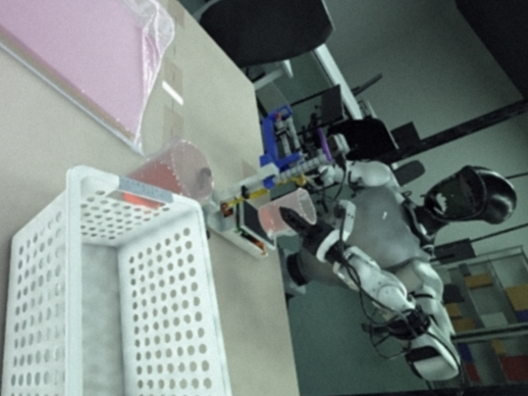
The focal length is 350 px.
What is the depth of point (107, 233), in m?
0.439
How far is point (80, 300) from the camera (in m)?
0.265
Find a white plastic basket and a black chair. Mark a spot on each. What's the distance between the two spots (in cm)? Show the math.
White plastic basket: at (61, 307), depth ≈ 28.1 cm
Black chair: at (281, 11), depth ≈ 150.4 cm
Gap in the image plane ≈ 92.9 cm
Depth gap = 150.4 - 28.1 = 122.3 cm
Distance = √(gap in the image plane² + depth gap²) = √(92.9² + 122.3²) = 153.6 cm
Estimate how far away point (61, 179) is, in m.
0.462
